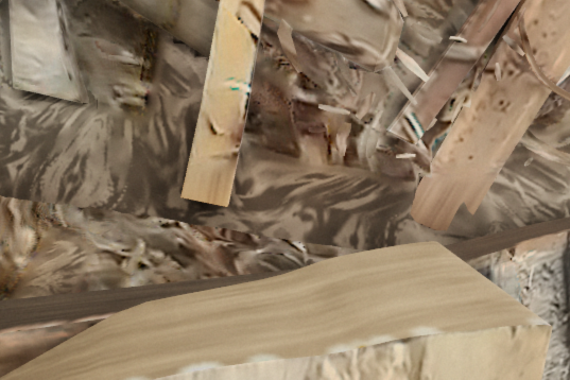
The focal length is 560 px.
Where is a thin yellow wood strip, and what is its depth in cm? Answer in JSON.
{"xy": [216, 155], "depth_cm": 22.4}
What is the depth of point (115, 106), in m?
0.247
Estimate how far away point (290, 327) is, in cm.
14.2
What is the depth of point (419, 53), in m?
0.220
